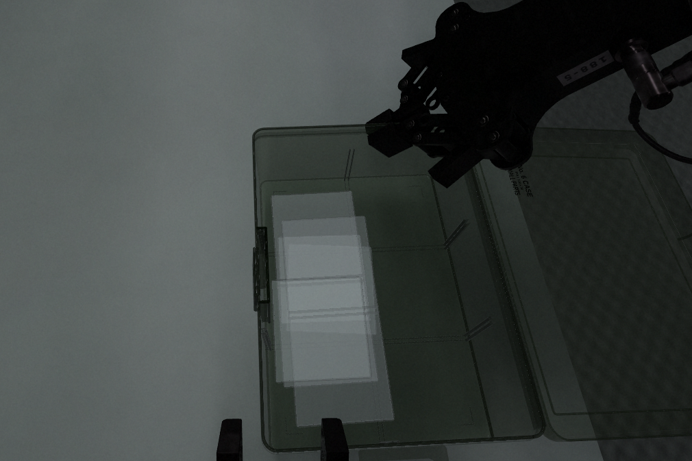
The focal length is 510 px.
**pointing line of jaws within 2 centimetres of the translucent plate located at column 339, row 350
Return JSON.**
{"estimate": false}

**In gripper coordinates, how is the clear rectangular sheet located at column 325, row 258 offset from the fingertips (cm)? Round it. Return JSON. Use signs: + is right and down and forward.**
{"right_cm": 3, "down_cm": -3, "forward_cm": 10}

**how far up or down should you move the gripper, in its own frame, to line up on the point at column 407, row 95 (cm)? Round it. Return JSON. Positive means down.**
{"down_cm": -12}

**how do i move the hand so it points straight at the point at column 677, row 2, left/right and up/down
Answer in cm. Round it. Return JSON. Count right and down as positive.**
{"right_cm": 15, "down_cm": -16}

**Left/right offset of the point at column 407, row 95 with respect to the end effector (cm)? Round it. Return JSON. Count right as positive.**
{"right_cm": 7}

